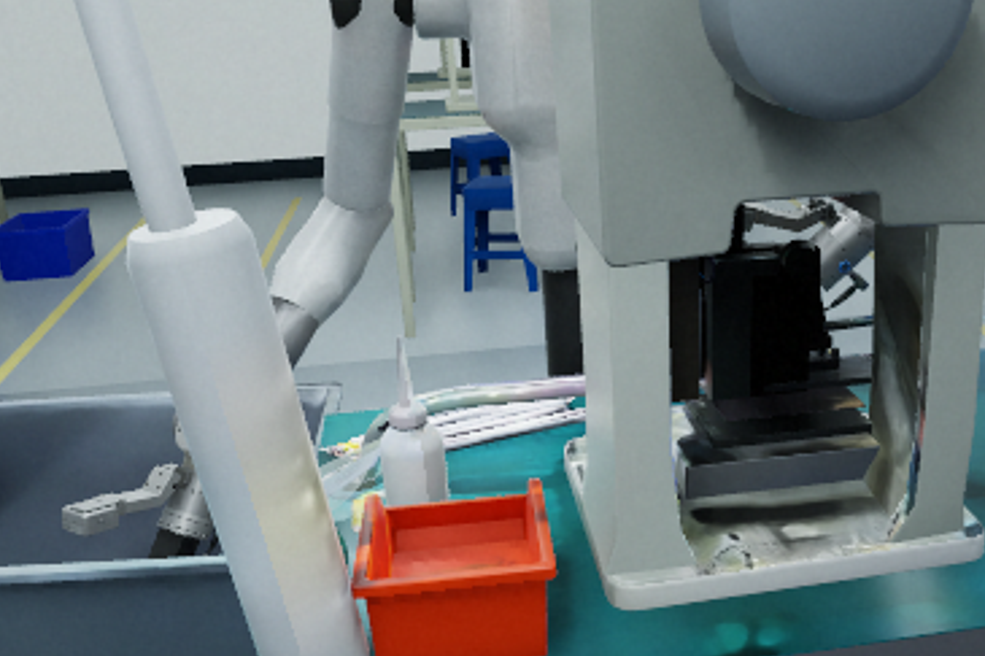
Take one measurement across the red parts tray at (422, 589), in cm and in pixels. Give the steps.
Real span: about 13.7 cm
Edges: (351, 587), (555, 567)
Apparent span = sqrt((555 - 351)^2 + (587 - 567)^2) = 205 px
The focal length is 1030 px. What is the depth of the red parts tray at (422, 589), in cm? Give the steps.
Distance from the camera = focal length * real span / apparent span = 1030 * 13.7 / 205 = 68.8 cm
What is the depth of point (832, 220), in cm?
111.3
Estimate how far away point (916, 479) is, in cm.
79.6
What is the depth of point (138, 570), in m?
0.928
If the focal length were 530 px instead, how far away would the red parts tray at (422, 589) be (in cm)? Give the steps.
Distance from the camera = focal length * real span / apparent span = 530 * 13.7 / 205 = 35.4 cm
